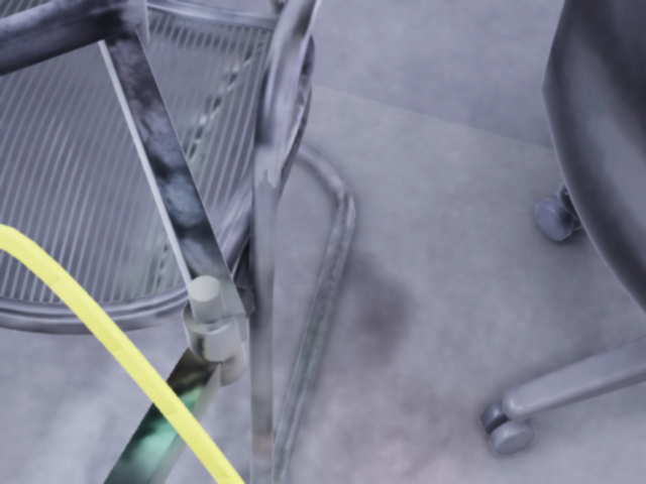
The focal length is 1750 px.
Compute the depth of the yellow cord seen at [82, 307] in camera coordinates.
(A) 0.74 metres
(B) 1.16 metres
A
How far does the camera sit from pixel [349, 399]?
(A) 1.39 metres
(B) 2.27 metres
B
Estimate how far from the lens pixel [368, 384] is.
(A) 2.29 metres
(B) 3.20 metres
A
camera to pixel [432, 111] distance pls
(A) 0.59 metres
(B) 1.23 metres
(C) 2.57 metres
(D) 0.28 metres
C
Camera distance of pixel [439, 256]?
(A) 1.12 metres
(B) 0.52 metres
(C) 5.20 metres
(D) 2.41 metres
D
